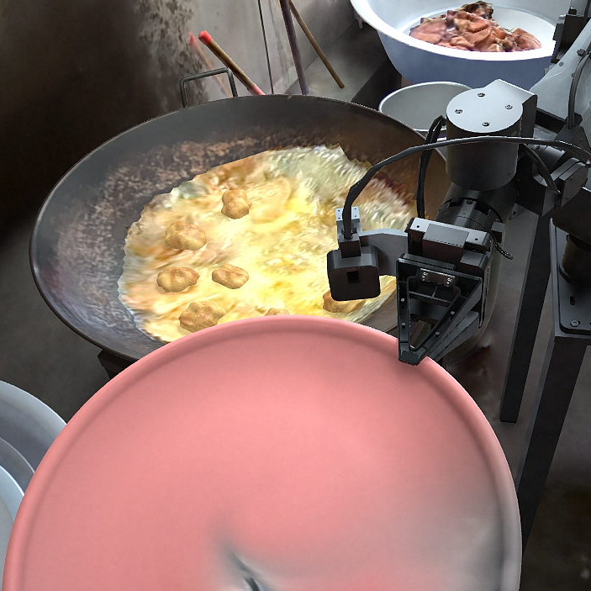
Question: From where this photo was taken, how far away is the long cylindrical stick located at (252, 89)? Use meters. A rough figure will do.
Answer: 1.8m

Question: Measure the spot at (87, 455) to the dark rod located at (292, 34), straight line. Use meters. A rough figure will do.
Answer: 1.6m

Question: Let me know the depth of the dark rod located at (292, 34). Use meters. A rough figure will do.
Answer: 1.9m

